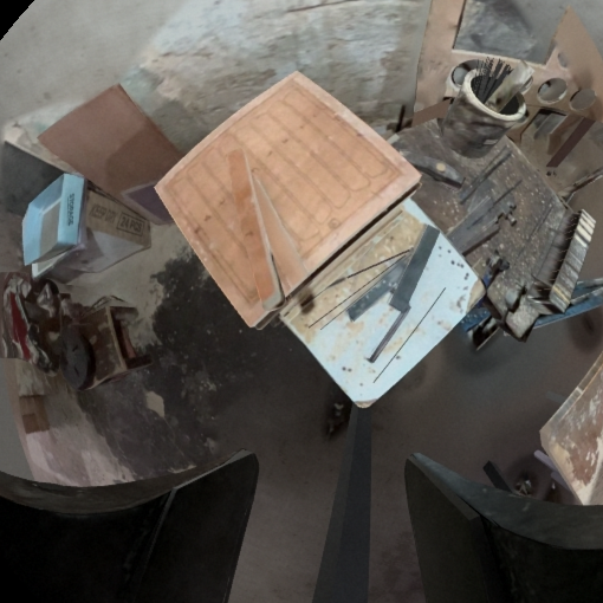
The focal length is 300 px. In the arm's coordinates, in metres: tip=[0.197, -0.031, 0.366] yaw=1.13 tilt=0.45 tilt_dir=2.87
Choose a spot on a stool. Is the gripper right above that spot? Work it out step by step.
Stool: pixel (347, 343)
Going straight down, the gripper lands at: (359, 337)
Offset right in the image ≈ -0.018 m
Offset up in the image ≈ -0.009 m
Image right, in the arm's axes = (cos(yaw), sin(yaw)) = (cos(1.13), sin(1.13)) = (0.427, 0.904)
Image up, in the arm's axes = (-sin(yaw), cos(yaw)) = (-0.904, 0.427)
Move = offset right × image right + offset up × image up = -0.018 × (0.427, 0.904) + (-0.009) × (-0.904, 0.427) = (0.000, -0.020) m
Target = tip + move = (0.197, -0.031) + (0.000, -0.020) = (0.197, -0.051) m
Length of the move = √(0.000² + (-0.020)²) = 0.02000 m
Lined up (within 0.02 m)? 0.02000 ≥ 0.02, so no
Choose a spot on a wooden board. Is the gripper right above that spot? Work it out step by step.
Wooden board: pixel (318, 209)
Going straight down, the gripper lands at: (359, 337)
Offset right in the image ≈ -0.036 m
Offset up in the image ≈ 0.144 m
Image right, in the arm's axes = (cos(yaw), sin(yaw)) = (cos(1.13), sin(1.13)) = (0.427, 0.904)
Image up, in the arm's axes = (-sin(yaw), cos(yaw)) = (-0.904, 0.427)
Move = offset right × image right + offset up × image up = -0.036 × (0.427, 0.904) + 0.144 × (-0.904, 0.427) = (-0.146, 0.029) m
Target = tip + move = (0.197, -0.031) + (-0.146, 0.029) = (0.051, -0.002) m
Length of the move = √((-0.146)² + 0.029²) = 0.149 m
Lined up (within 0.02 m)? 0.149 ≥ 0.02, so no
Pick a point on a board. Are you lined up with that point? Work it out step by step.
Board: pixel (402, 216)
Going straight down, the gripper lands at: (359, 337)
Offset right in the image ≈ 0.063 m
Offset up in the image ≈ 0.172 m
Image right, in the arm's axes = (cos(yaw), sin(yaw)) = (cos(1.13), sin(1.13)) = (0.427, 0.904)
Image up, in the arm's axes = (-sin(yaw), cos(yaw)) = (-0.904, 0.427)
Move = offset right × image right + offset up × image up = 0.063 × (0.427, 0.904) + 0.172 × (-0.904, 0.427) = (-0.129, 0.130) m
Target = tip + move = (0.197, -0.031) + (-0.129, 0.130) = (0.068, 0.099) m
Length of the move = √((-0.129)² + 0.130²) = 0.183 m
Lined up (within 0.02 m)? 0.183 ≥ 0.02, so no
